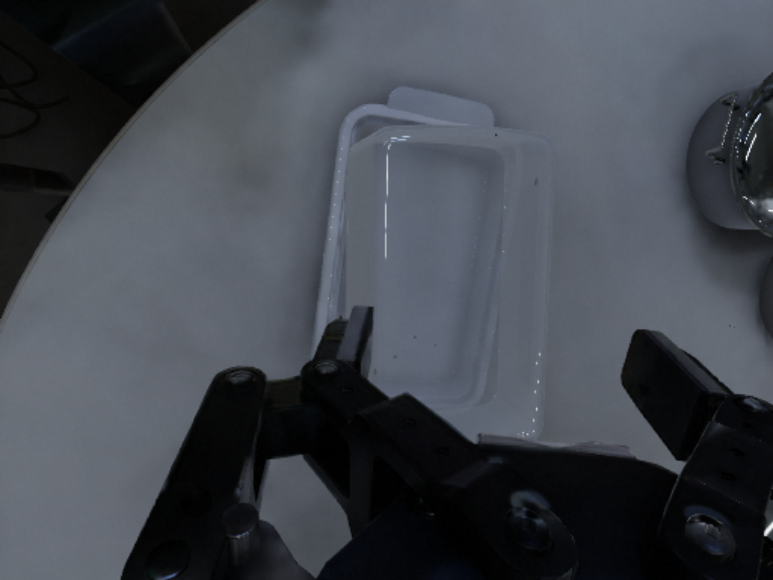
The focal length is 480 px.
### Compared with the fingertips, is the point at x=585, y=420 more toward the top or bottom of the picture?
Bottom

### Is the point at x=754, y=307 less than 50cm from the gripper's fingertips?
Yes

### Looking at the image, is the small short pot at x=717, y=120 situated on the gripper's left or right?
Right

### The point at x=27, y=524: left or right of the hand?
Left

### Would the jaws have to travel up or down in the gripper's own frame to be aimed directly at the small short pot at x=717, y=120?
Up

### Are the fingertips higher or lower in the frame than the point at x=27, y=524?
Higher

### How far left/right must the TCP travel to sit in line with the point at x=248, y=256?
Left: 11.7cm

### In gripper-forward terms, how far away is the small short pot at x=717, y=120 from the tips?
15.8cm

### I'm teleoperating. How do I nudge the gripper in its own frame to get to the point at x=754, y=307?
Right: 20.7cm, down: 6.2cm, forward: 16.2cm

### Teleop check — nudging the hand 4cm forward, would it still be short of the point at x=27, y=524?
No

